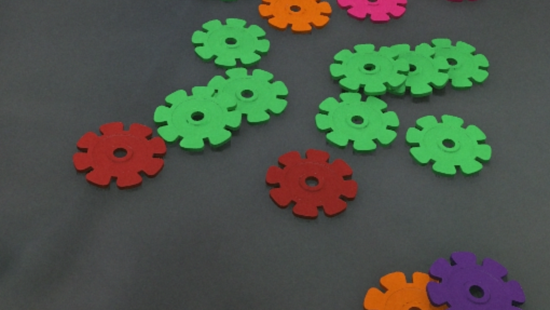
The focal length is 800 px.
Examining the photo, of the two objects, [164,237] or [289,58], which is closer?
[164,237]

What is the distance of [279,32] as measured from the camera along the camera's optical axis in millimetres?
343

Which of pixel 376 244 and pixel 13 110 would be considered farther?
pixel 13 110

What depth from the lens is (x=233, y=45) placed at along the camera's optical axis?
0.33 m

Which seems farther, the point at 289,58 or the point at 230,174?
the point at 289,58

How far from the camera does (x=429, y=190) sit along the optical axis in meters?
0.28

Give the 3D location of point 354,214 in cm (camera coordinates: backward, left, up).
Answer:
(-27.3, -2.7, -2.0)

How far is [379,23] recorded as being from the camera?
1.154 ft

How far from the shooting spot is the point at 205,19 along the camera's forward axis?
34.6cm

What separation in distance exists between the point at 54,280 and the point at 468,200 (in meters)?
0.14

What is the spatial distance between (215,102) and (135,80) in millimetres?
36

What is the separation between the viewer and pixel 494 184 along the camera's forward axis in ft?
0.94

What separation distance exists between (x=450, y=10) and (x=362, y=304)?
171 mm

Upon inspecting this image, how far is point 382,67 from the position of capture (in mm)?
324

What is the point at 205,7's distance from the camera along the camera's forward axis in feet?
1.16

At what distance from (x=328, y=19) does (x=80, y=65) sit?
10.7 centimetres

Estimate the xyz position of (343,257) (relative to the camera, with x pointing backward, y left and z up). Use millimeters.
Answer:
(-260, -22, -34)
